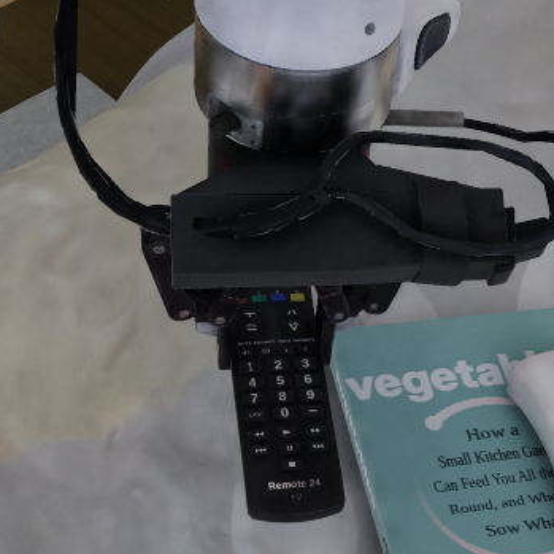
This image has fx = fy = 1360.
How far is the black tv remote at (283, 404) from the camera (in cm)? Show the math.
Physical size ≈ 4.9 cm
Opposite edges: (235, 410), (328, 399)
Apparent size = √((328 - 235)² + (410 - 399)²) = 94 px
Depth = focal length · physical size / apparent size = 1360 · 4.9 / 94 = 70.9 cm
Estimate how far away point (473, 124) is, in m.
0.623
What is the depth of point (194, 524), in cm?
76.7
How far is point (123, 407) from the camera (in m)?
0.823
